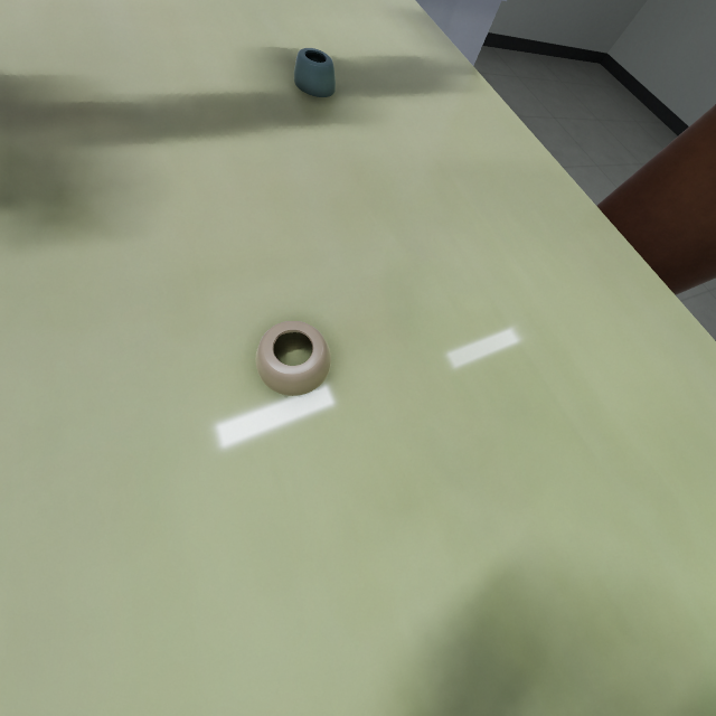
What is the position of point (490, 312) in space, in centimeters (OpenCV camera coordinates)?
(9.2, -3.1, 17.0)

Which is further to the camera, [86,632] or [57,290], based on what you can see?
[57,290]

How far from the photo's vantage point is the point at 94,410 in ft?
0.345

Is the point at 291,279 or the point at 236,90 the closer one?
the point at 291,279

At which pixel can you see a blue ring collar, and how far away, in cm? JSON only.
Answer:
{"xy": [311, 82], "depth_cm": 21.2}

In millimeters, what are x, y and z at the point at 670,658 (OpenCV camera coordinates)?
(146, 141, 115)

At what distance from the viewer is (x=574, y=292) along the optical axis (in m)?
0.195

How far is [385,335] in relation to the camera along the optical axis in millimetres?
147

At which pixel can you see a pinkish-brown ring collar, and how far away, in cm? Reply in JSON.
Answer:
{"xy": [304, 383], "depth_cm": 11.4}

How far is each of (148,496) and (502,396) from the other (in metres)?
0.181

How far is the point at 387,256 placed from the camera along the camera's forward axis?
0.169m

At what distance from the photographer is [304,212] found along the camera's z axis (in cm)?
16.9

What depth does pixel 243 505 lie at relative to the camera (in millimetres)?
104

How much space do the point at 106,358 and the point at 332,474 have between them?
11.7 centimetres

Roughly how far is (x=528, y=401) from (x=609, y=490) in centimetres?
6.3

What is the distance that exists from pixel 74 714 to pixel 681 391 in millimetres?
351

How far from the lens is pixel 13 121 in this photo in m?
0.149

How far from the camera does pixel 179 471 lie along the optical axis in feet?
0.339

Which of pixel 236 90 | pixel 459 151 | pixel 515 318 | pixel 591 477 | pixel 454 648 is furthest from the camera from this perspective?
pixel 459 151
